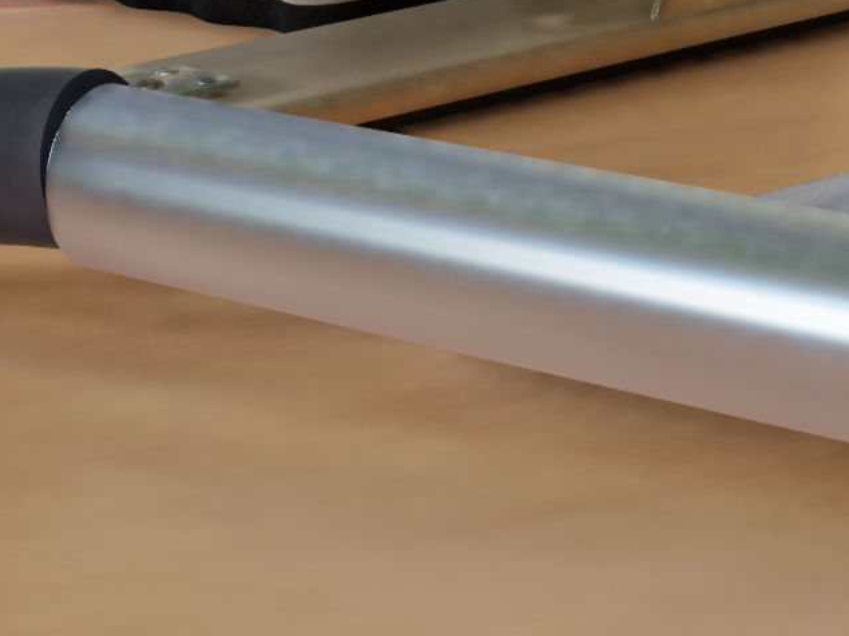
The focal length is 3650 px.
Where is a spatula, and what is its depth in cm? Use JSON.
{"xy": [147, 198], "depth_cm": 35.1}
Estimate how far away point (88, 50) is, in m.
0.526
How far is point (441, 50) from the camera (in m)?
0.490
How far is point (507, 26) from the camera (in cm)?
50.4
